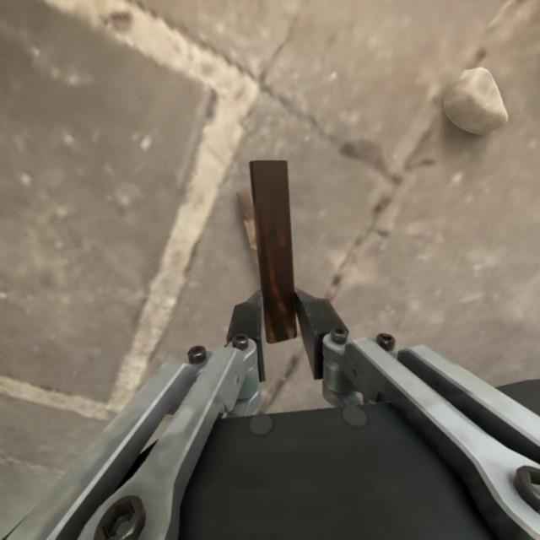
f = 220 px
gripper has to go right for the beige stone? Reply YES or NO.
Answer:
YES.
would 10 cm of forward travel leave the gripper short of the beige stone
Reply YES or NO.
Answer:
NO.
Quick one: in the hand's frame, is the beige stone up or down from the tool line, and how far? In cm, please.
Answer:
12 up
